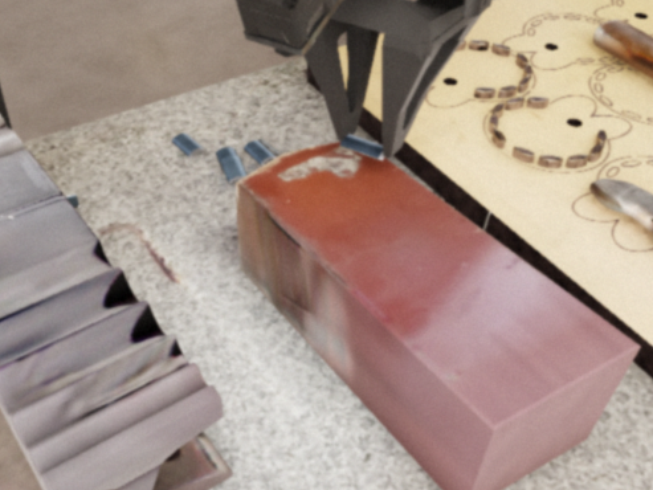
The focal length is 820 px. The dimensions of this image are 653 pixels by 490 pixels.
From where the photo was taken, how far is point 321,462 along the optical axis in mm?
372

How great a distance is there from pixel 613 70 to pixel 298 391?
1.154 feet

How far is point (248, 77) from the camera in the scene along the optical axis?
615 mm

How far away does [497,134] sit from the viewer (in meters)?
0.530

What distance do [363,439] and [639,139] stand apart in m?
0.283

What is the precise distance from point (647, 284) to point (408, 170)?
164mm

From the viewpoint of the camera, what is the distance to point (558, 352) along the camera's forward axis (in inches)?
13.32

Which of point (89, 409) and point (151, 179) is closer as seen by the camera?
point (89, 409)

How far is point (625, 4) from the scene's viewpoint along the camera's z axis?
674mm

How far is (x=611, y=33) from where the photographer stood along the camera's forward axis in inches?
23.60

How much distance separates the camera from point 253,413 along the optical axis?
0.390 metres

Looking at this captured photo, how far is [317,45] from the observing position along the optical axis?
36.5cm

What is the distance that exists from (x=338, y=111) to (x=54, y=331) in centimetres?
18.0

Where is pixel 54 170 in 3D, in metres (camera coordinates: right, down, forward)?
(-0.177, -0.049, 0.525)

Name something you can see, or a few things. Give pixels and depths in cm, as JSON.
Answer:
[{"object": "grey grooved anvil", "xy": [57, 452], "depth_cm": 24.1}, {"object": "mallet", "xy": [619, 40], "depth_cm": 59.4}, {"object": "red brown block", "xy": [449, 393], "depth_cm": 32.6}]

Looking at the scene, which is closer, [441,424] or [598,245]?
[441,424]

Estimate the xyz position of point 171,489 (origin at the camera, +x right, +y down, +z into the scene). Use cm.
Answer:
(-6.5, 10.2, 34.0)

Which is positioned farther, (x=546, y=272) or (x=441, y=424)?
(x=546, y=272)
